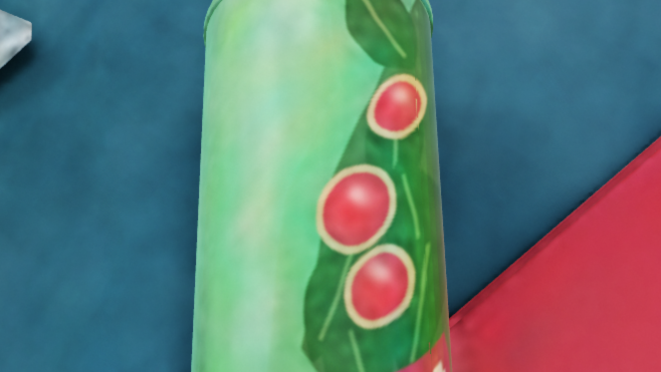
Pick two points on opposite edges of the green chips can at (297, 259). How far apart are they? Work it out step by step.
Real size ≈ 6.1 cm
Endpoints: (196, 265), (444, 252)
Size in the image = √((444 - 196)² + (265 - 252)²) = 248 px
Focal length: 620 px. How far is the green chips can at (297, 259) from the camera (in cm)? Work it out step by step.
Distance from the camera = focal length · real size / size in the image = 620 · 6.1 / 248 = 15.2 cm
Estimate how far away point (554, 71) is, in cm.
21.1
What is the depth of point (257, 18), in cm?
15.9
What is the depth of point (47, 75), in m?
0.243
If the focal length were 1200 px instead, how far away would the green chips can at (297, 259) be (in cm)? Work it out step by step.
Distance from the camera = focal length · real size / size in the image = 1200 · 6.1 / 248 = 29.5 cm
